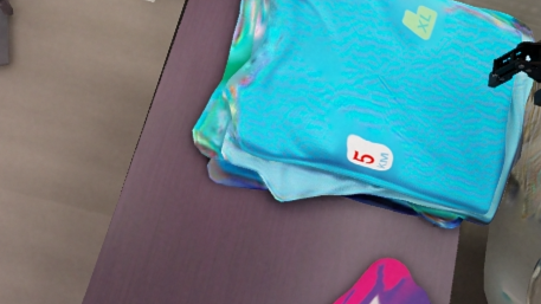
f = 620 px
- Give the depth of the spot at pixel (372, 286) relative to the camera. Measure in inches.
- It's roughly 27.5 inches from the lens.
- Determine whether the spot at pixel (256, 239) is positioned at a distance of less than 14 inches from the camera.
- No
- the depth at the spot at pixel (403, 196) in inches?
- Close to 28.2 inches.
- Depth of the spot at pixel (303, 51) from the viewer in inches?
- 29.4 inches, roughly.
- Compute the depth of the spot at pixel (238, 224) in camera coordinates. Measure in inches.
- 28.3 inches, roughly.
